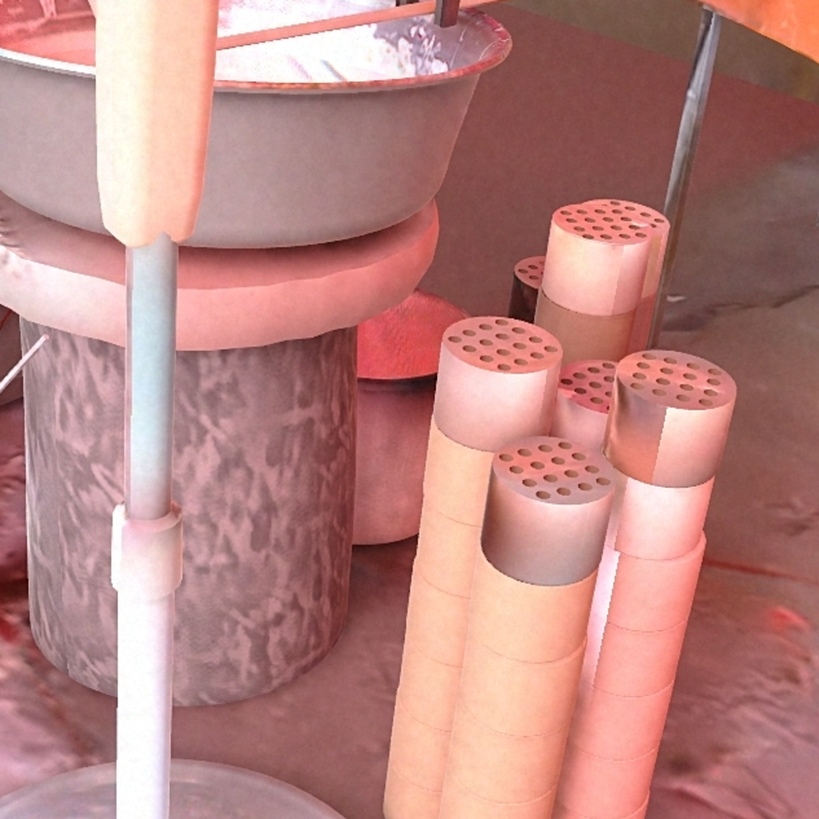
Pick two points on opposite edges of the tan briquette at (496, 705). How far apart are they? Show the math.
True span ~ 9.9 cm
Edges: (456, 699), (570, 718)
Span in the image = sqrt((570 - 456)**2 + (718 - 699)**2) = 116 px
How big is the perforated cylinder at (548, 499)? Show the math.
True span ~ 12.3 cm
Edges: (533, 584), (560, 438)
Span in the image = sqrt((560 - 533)**2 + (584 - 438)**2) = 148 px
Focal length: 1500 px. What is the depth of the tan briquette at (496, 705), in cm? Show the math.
Distance from the camera = focal length * true span / span in the image = 1500 * 9.9 / 116 = 128.0 cm
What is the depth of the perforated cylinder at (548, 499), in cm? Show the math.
Distance from the camera = focal length * true span / span in the image = 1500 * 12.3 / 148 = 124.7 cm
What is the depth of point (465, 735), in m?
1.28
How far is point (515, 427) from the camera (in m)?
1.22
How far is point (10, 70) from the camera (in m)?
1.18
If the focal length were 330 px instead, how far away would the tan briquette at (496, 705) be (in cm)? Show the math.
Distance from the camera = focal length * true span / span in the image = 330 * 9.9 / 116 = 28.2 cm
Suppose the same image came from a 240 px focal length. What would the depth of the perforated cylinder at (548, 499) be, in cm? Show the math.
Distance from the camera = focal length * true span / span in the image = 240 * 12.3 / 148 = 19.9 cm
